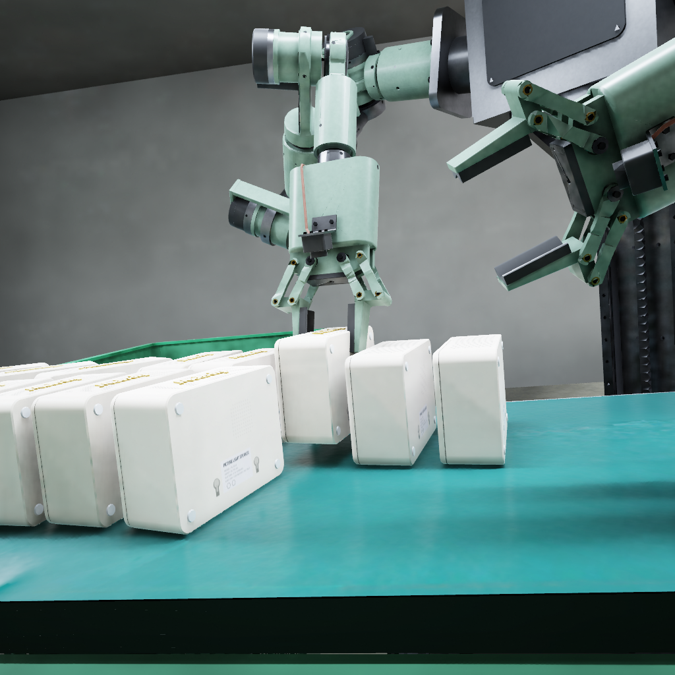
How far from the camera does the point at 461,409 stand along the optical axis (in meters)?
0.471

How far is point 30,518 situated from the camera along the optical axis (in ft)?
1.388

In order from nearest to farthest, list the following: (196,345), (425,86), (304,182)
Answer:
(304,182), (425,86), (196,345)

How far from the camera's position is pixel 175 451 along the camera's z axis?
0.378m

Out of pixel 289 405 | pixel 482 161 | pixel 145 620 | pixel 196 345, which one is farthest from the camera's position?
pixel 196 345

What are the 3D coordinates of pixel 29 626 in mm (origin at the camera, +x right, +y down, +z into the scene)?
(-175, 165, 319)

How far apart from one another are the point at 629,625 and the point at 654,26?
2.262 ft

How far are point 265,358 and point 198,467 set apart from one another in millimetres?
198

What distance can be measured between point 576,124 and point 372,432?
28.5 centimetres

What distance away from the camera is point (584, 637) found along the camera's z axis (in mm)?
278

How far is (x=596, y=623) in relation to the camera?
0.277 metres

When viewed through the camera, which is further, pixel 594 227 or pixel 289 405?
pixel 289 405

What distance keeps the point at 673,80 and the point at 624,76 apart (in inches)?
1.08

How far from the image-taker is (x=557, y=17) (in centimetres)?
75.4

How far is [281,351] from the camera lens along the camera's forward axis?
0.514 metres

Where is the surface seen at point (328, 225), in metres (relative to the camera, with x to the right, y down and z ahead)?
(-0.009, -0.115, 0.573)

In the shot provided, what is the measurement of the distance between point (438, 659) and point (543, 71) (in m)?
0.769

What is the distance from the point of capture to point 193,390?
15.66 inches

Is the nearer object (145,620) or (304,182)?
(145,620)

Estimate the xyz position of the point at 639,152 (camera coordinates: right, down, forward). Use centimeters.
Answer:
(17.9, -11.0, 33.2)

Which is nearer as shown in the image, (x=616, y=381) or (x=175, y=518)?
(x=175, y=518)

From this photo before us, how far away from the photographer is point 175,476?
377 mm

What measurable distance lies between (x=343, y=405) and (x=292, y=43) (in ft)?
1.305
